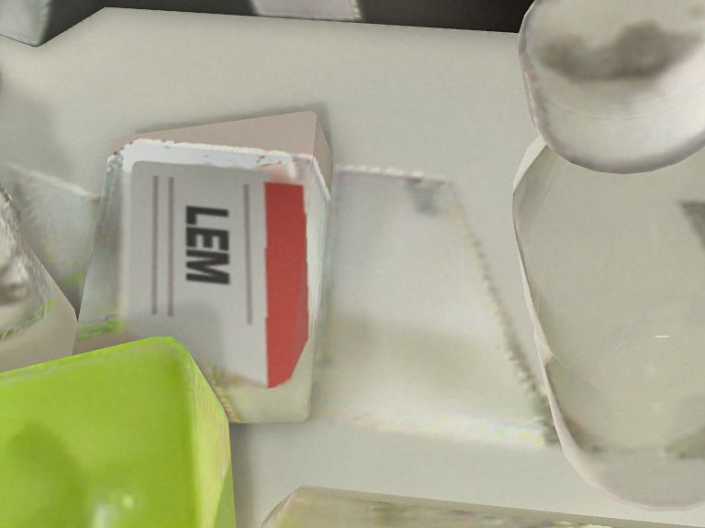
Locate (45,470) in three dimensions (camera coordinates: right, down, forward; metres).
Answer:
(-0.057, 0.038, 0.292)

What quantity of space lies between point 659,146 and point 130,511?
12.2 centimetres

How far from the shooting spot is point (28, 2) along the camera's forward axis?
0.397m

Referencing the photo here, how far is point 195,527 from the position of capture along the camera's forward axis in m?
0.279

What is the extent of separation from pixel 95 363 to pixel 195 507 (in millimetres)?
38

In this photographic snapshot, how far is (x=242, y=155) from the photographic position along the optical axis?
35.4cm

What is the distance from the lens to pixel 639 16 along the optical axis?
0.218 meters

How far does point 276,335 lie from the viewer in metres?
0.328

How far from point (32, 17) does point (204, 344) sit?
11.8 centimetres

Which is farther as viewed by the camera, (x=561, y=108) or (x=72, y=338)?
(x=72, y=338)

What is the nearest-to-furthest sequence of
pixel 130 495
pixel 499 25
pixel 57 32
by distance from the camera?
pixel 130 495 → pixel 499 25 → pixel 57 32

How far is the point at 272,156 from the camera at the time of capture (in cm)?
35.2

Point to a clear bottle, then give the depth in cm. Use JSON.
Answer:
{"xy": [668, 392], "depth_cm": 26.1}

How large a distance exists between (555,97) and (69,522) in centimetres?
12.6

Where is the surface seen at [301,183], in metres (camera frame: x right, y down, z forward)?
(-0.011, -0.018, 0.347)

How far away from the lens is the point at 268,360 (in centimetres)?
32.5

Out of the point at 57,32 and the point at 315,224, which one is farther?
the point at 57,32

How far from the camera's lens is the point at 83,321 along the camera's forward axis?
1.114 ft
